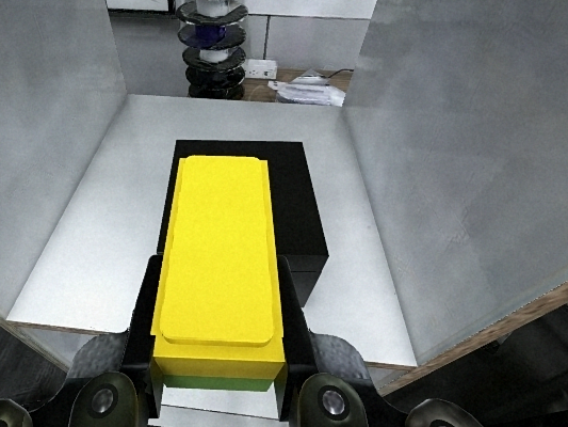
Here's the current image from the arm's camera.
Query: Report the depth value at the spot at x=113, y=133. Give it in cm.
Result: Around 32.8 cm.
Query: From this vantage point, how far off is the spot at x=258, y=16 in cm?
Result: Around 102.7 cm.
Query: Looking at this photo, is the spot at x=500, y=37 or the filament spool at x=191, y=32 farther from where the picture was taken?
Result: The filament spool at x=191, y=32.
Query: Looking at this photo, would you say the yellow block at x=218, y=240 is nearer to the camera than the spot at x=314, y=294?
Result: Yes.
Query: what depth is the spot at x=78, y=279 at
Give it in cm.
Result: Around 23.1 cm.
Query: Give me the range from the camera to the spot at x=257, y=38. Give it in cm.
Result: Around 109.2 cm.
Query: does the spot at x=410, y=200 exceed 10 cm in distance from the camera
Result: Yes.
